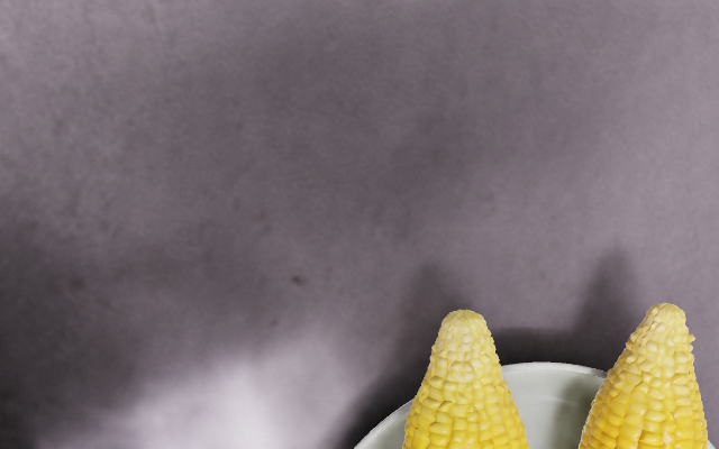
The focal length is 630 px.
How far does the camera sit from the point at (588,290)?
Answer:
Roughly 28.0 cm.
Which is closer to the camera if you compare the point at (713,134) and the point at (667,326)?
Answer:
The point at (667,326).
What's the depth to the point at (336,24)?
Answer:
Roughly 26.5 cm.
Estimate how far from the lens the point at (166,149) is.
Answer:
Roughly 25.3 cm.
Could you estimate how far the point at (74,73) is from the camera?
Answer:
Roughly 24.9 cm.
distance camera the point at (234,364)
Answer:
Roughly 25.6 cm.
